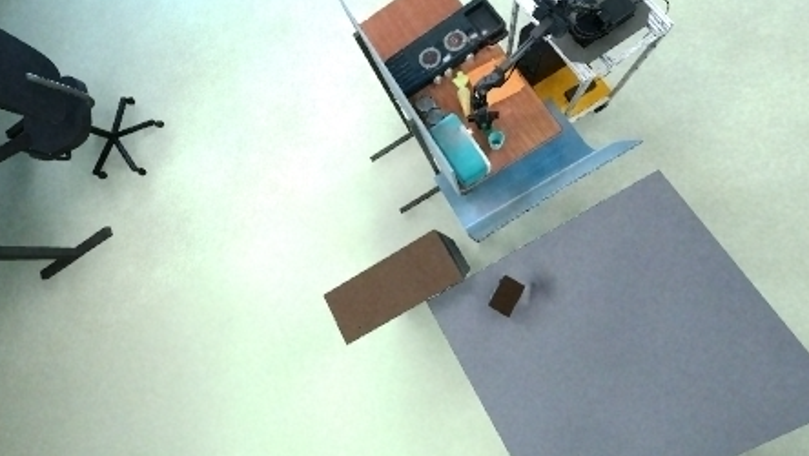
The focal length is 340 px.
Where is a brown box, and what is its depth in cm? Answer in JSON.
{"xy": [503, 296], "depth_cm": 104.8}
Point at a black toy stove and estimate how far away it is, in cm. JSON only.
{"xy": [416, 72], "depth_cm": 129.9}
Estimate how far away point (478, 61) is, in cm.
129.4
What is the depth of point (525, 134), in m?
1.21
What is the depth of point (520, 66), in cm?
172.6
